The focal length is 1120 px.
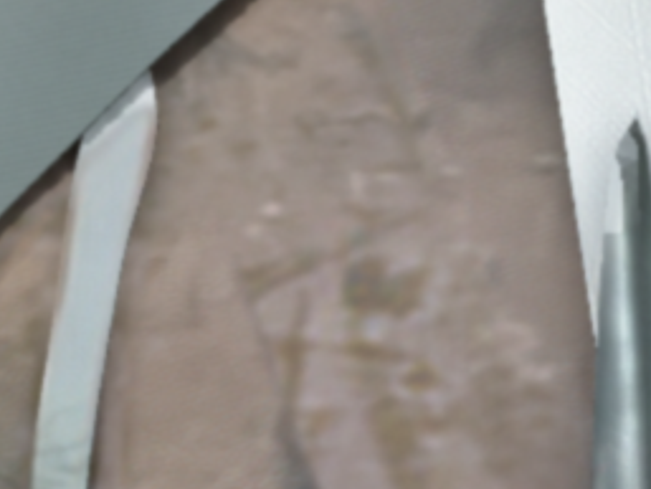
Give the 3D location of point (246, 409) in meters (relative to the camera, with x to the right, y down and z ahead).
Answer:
(-0.020, 0.041, 0.284)

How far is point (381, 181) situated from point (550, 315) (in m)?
0.056

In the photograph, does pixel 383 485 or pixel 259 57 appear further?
pixel 259 57

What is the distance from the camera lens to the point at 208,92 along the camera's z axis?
30.5 cm

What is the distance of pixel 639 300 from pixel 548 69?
0.234 ft

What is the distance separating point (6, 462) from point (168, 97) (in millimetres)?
103

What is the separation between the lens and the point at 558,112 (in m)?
0.291

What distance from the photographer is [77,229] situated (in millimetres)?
298

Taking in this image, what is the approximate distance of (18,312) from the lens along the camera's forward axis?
298 millimetres

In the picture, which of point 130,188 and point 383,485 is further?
point 130,188

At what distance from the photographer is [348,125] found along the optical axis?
297mm

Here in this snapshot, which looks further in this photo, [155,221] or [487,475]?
[155,221]

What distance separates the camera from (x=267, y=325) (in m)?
0.288

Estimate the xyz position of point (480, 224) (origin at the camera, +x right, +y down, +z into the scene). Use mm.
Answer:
(40, -5, 287)

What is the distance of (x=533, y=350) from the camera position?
27.8cm

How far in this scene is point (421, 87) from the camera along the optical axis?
0.975 feet

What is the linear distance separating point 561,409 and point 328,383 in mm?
59
